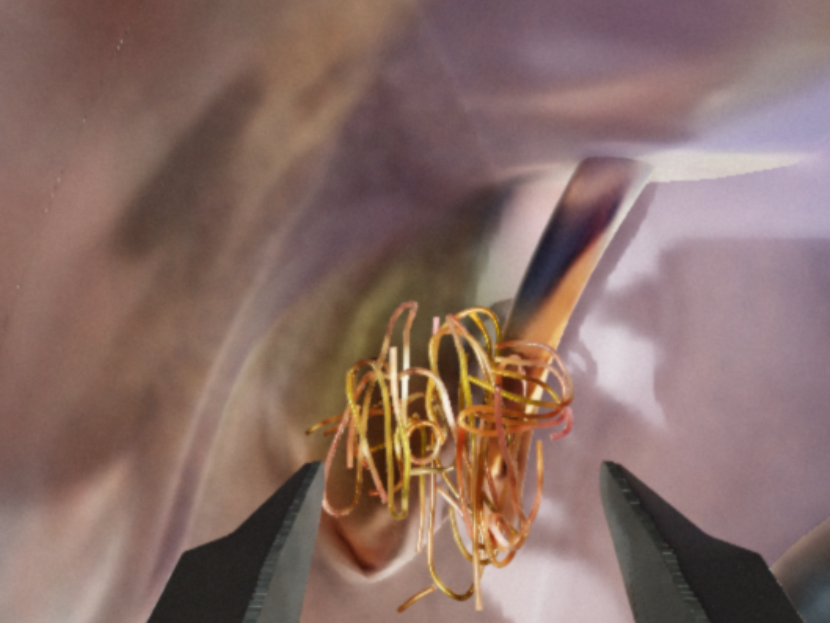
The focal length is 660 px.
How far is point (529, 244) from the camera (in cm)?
24.5
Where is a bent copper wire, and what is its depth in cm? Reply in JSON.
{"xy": [568, 416], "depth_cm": 20.2}
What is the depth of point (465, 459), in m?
0.20
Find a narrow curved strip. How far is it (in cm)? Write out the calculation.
Position in the image: (556, 250)
Opposite edges: (541, 233), (596, 263)
Size in the image = √((596 - 541)² + (263 - 233)²) = 63 px
Real size ≈ 1.8 cm
Depth = focal length × real size / size in the image = 660 × 1.8 / 63 = 18.9 cm
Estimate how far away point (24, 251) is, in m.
0.08
